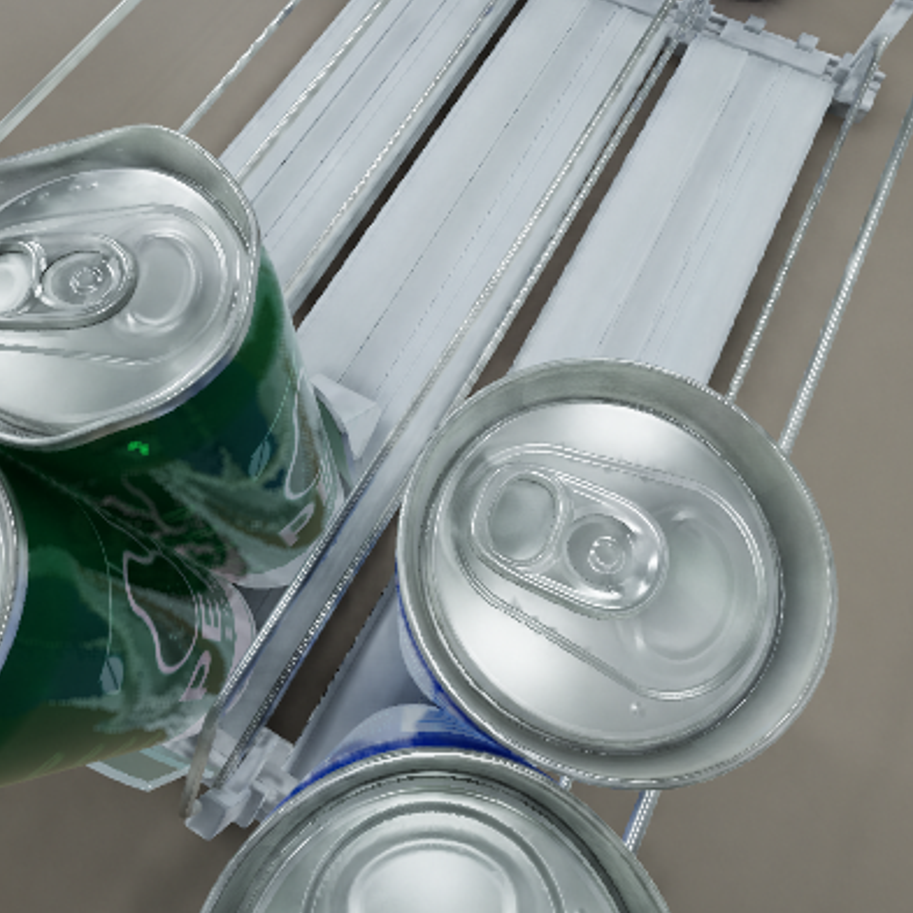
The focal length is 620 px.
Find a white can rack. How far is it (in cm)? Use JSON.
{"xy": [423, 247], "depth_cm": 24.6}
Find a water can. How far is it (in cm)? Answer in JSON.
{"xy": [591, 491], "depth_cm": 7.7}
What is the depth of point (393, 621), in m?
0.20
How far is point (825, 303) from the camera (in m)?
0.25
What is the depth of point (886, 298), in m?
0.25
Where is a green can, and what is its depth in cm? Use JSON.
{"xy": [80, 286], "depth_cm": 8.7}
